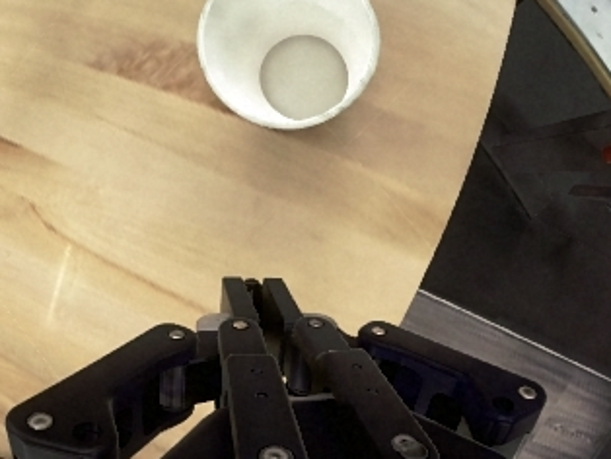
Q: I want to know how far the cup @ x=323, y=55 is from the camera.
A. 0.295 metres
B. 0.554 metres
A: A.
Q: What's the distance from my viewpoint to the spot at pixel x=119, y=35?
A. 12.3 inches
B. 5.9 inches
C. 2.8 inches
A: A.
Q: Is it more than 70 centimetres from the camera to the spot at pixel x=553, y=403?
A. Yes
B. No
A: A.
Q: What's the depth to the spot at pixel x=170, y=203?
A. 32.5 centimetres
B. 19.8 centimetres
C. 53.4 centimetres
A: A.
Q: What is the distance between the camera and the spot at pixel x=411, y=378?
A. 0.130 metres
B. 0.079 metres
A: A.
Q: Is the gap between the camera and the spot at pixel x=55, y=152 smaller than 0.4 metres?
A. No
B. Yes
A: B.
